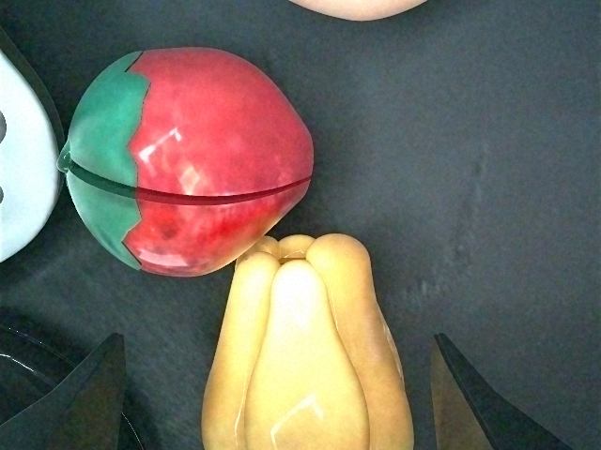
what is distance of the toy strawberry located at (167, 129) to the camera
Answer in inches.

5.1

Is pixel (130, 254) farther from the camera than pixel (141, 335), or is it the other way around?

pixel (141, 335)

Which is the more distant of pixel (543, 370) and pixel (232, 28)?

pixel (543, 370)

